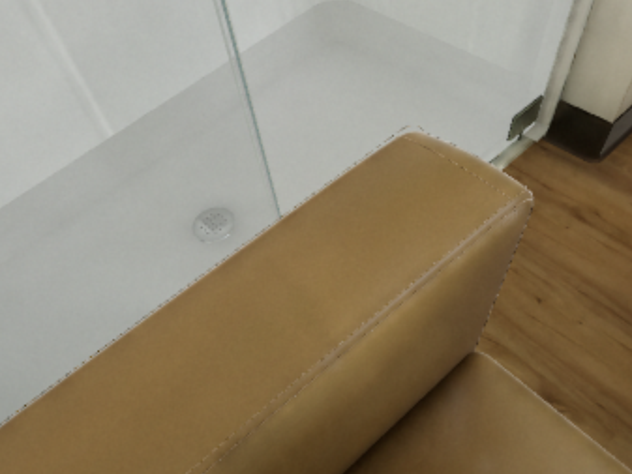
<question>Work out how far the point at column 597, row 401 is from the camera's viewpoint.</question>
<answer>~94.4 cm</answer>
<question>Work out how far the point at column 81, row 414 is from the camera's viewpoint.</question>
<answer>~26.4 cm</answer>
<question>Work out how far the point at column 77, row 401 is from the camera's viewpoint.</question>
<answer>~27.0 cm</answer>
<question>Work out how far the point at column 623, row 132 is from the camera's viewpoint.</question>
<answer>~131.0 cm</answer>
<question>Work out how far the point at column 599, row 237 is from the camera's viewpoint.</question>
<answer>~116.5 cm</answer>
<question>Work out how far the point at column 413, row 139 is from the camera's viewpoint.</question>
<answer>~37.6 cm</answer>
